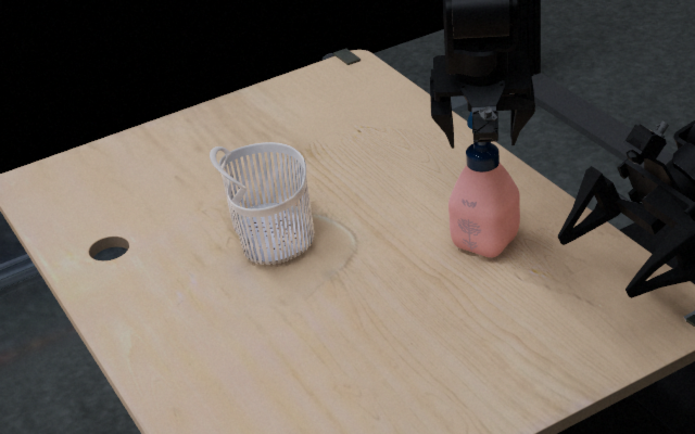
### I need the actual distance from the white basket at pixel [301, 229] to point [294, 314], not the on-screen one.
approximately 0.11 m

### Looking at this photo, what's the depth of the pink pump bottle at pixel [471, 205]?
approximately 1.39 m

### Does the gap between the lens and the white basket at pixel [301, 229] exceed 1 m? Answer yes or no.
yes

### Range to point [352, 426]?
approximately 1.23 m

### Estimate how far from the lens point [16, 246] is.
approximately 2.59 m

